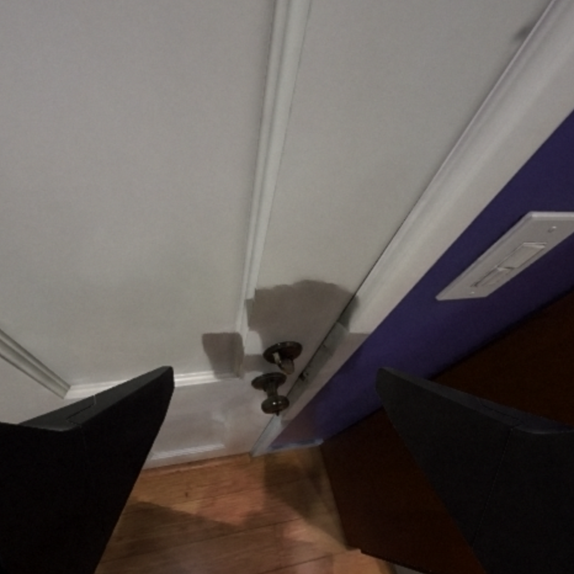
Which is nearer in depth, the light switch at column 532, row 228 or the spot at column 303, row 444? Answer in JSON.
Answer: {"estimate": "light switch at column 532, row 228"}
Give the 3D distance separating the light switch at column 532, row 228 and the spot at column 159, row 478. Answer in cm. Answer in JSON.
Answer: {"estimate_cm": 136.1}
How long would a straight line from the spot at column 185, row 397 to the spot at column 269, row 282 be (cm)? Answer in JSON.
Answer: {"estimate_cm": 32.8}
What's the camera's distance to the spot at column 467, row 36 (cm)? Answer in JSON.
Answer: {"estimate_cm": 16.9}
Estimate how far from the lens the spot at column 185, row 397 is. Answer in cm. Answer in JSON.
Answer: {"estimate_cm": 43.5}
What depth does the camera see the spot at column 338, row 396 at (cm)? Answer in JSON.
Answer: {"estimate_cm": 65.1}
